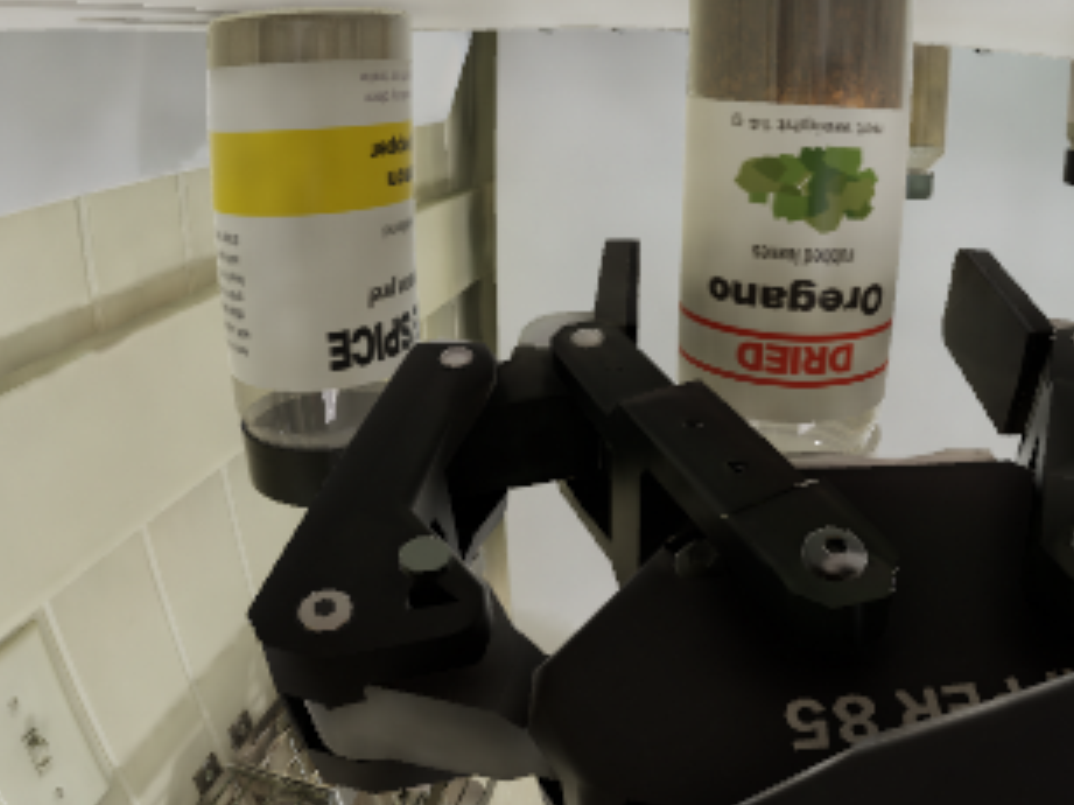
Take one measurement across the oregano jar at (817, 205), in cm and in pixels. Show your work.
Physical size ≈ 4.0 cm
Edge pixels: (682, 200), (901, 209)
Apparent size = sqrt((901 - 682)^2 + (209 - 200)^2) = 219 px
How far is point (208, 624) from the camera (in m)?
0.43
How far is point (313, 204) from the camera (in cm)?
21.7
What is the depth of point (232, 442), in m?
0.44
